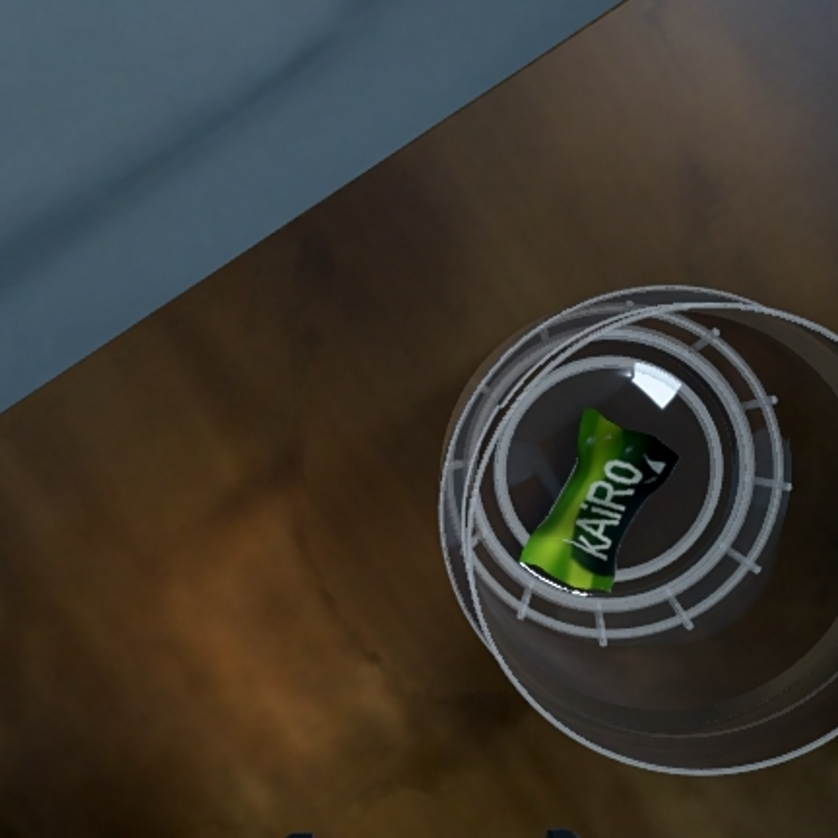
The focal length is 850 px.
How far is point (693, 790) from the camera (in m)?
0.24
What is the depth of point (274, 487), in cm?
23.1
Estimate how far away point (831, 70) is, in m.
0.22
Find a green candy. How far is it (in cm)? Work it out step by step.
Position in the image: (575, 557)
Endpoints: (565, 581), (633, 430)
Size in the image = √((633 - 565)² + (581 - 430)²) = 166 px
Physical size ≈ 4.3 cm
Depth = focal length · physical size / size in the image = 850 · 4.3 / 166 = 22.0 cm
